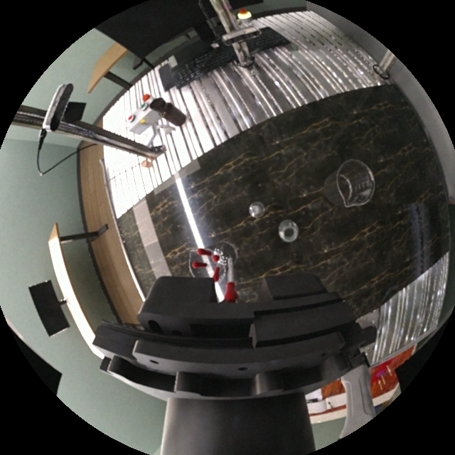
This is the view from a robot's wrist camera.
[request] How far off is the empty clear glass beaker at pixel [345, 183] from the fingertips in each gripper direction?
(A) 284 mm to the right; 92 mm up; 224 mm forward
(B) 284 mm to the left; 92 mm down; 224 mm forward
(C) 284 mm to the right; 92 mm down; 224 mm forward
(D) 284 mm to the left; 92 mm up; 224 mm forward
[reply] (A)
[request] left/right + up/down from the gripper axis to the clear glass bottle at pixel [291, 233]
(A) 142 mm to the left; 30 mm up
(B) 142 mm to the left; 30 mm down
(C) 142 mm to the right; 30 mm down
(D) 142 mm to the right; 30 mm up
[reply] (C)
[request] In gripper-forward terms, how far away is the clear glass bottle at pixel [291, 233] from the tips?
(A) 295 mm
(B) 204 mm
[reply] (B)
